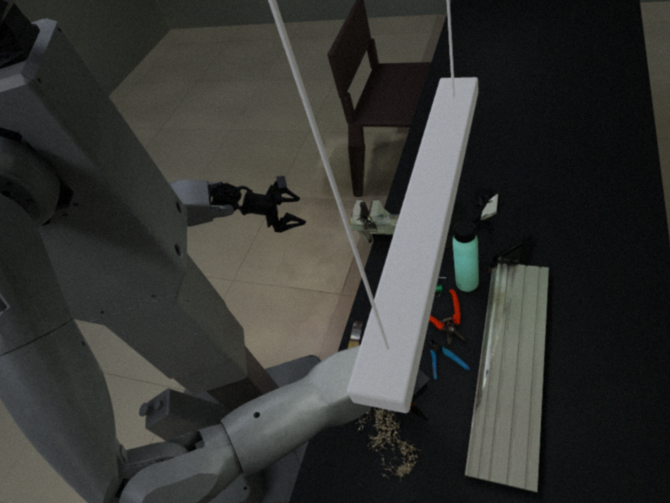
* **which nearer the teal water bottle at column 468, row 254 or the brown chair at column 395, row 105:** the teal water bottle
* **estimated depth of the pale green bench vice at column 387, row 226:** 1389 mm
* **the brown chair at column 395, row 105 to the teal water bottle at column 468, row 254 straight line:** 1473 mm
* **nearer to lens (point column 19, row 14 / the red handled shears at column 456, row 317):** point column 19, row 14
